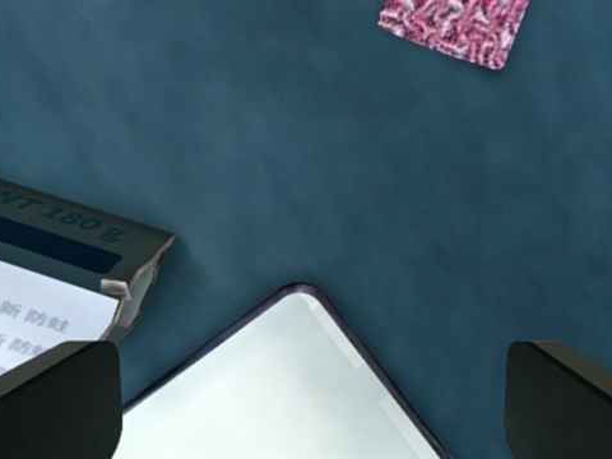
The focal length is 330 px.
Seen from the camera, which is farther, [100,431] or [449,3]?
[449,3]

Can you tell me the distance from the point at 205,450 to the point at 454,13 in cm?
21.7

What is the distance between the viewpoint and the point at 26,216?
0.13 m

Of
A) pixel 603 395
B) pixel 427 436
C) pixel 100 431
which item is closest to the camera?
pixel 603 395

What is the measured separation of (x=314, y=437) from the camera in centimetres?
14.9

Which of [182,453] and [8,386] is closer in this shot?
[8,386]

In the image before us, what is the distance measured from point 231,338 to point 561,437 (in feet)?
0.41

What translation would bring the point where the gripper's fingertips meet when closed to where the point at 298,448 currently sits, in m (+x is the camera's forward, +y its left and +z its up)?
(0.087, 0.004, -0.068)

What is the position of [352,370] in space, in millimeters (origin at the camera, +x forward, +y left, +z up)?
(145, -21, -62)

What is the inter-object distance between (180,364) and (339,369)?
70mm

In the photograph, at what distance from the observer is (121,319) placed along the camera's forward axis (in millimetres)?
153

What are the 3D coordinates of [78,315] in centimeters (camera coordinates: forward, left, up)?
(10.7, 6.9, -2.7)

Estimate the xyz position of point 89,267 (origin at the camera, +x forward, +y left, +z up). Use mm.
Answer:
(116, 71, -13)

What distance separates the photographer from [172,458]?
0.504 feet

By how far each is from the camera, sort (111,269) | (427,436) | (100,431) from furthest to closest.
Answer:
1. (427,436)
2. (111,269)
3. (100,431)

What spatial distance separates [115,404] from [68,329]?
5.9cm

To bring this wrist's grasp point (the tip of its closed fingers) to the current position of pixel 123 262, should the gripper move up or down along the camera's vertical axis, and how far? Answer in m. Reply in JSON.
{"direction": "up", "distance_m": 0.018}

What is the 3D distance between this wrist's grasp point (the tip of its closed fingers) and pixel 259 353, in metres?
0.09

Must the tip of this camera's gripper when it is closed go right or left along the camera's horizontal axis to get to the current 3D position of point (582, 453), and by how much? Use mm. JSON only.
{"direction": "right", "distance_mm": 34}

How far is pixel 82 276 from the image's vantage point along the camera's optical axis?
0.364ft

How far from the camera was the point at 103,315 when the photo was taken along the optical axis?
107 millimetres

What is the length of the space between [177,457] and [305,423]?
0.06m

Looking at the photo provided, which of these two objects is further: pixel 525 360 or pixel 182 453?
pixel 182 453

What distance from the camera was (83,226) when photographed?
136mm

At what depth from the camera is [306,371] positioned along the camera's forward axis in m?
0.15

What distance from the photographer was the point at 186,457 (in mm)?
153
